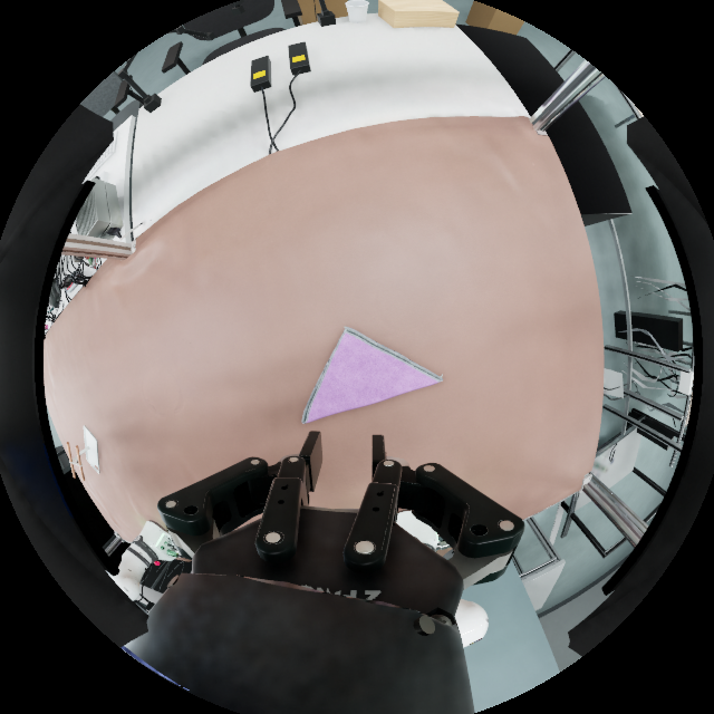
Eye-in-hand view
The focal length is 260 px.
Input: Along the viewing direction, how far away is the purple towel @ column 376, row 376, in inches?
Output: 20.7
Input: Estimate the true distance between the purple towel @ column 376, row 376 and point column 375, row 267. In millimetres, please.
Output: 221
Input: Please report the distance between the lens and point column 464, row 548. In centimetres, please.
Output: 6.1
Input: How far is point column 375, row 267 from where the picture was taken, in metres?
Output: 0.492
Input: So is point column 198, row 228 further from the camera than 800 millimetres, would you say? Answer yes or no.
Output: no
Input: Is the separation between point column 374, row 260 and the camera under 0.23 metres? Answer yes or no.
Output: no
